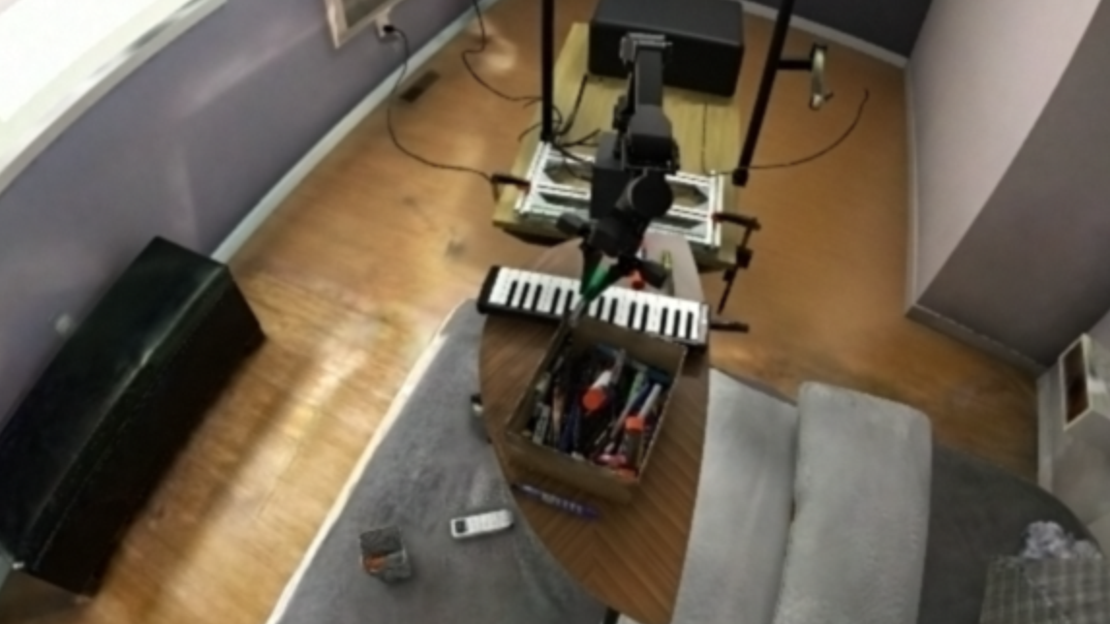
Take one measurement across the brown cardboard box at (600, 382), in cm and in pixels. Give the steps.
Actual size ≈ 25.5 cm
Endpoints: (561, 480), (623, 325)
Size in pixels = √((623 − 561)² + (480 − 325)²) = 167 px
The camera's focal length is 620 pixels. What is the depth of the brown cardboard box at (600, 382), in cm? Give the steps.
Depth = focal length × actual size / size in pixels = 620 × 25.5 / 167 = 94.7 cm
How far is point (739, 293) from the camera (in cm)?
232.9
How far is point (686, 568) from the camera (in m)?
1.149
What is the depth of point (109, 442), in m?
1.608
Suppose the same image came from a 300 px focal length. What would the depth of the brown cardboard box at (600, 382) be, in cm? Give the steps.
Depth = focal length × actual size / size in pixels = 300 × 25.5 / 167 = 45.8 cm
